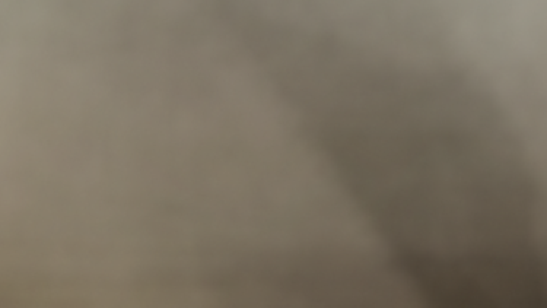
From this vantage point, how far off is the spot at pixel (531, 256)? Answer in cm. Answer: 15.4
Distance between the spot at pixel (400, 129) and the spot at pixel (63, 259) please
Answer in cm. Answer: 4.6
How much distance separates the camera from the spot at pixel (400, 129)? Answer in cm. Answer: 15.0
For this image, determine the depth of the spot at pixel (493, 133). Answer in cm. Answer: 15.0
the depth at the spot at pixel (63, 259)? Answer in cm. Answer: 14.9
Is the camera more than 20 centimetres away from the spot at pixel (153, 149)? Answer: No.
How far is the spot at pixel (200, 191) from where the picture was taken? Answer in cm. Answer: 14.9
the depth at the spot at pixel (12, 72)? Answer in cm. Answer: 14.5
